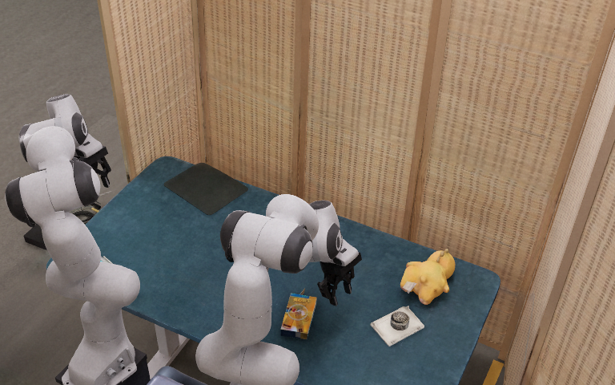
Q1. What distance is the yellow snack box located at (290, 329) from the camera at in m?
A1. 2.35 meters.

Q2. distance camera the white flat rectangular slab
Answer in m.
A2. 2.36 meters.

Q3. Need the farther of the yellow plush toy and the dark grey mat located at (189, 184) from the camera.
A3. The dark grey mat.

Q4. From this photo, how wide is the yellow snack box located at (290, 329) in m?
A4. 0.09 meters.

